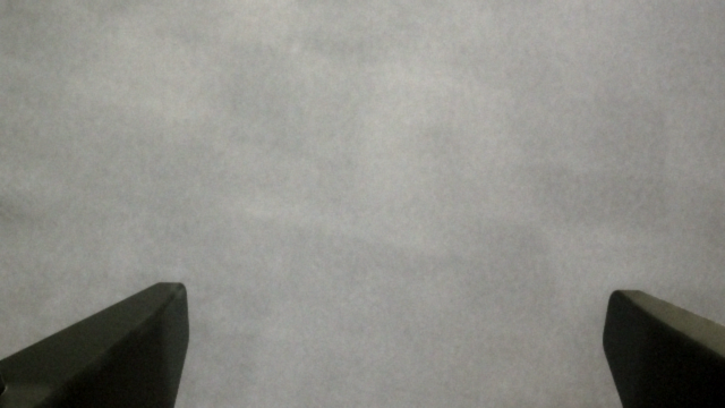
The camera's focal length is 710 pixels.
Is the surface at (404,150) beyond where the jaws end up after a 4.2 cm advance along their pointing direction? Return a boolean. True
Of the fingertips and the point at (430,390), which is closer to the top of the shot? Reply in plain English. The fingertips are nearer the top of the shot than the point at (430,390).
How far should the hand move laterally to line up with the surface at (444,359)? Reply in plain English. About 1.8 cm right.
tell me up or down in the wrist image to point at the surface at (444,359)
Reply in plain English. That's a move down.
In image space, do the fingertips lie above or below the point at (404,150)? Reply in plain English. The fingertips appear below the point at (404,150) in the photo.
